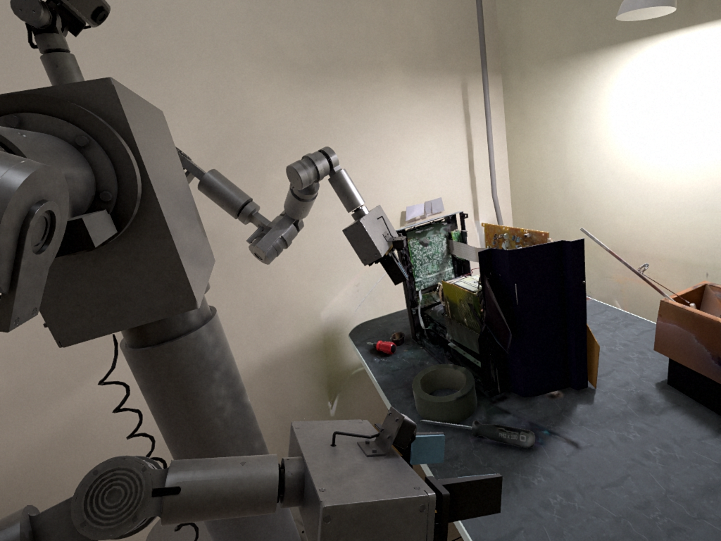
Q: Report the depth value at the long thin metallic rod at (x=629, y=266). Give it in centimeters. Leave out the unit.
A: 64.2
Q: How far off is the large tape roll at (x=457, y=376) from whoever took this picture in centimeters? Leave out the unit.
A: 75.6
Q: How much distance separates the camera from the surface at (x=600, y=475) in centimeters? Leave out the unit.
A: 53.9
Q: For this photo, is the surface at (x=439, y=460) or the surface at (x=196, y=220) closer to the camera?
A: surface at (x=439, y=460)
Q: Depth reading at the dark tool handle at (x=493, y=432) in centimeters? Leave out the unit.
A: 62.3
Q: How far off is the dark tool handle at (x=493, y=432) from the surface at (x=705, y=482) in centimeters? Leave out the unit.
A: 27.2
